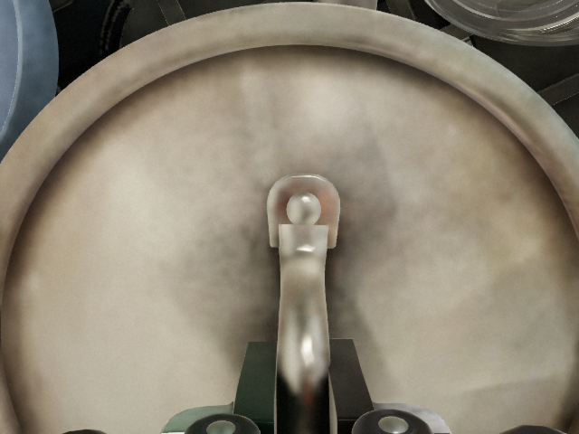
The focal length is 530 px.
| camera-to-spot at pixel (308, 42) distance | 142 mm |
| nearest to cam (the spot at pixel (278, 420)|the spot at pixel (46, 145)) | the spot at pixel (278, 420) |
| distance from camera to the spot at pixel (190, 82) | 145 mm |
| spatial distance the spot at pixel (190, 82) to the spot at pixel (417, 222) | 72 mm |
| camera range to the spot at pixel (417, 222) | 141 mm |
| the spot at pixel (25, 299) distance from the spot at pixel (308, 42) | 109 mm |
